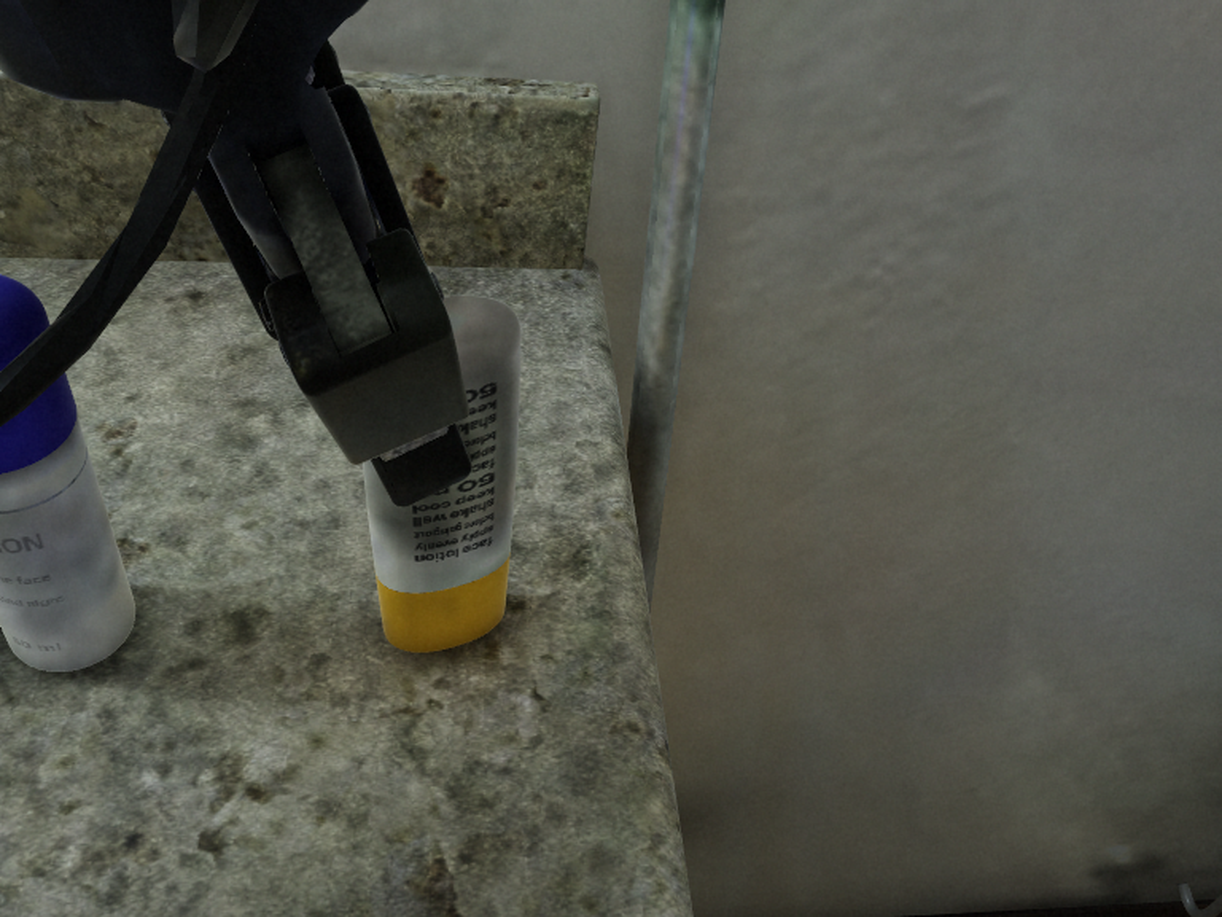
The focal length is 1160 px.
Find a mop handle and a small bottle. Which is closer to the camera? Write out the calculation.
Mop handle: pixel (670, 199), depth ~ 40.5 cm
Small bottle: pixel (77, 580), depth ~ 30.9 cm
Depths: 30.9 < 40.5
Closer to the camera: small bottle
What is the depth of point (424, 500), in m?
0.30
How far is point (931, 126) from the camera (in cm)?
47.1
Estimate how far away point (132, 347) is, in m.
0.43
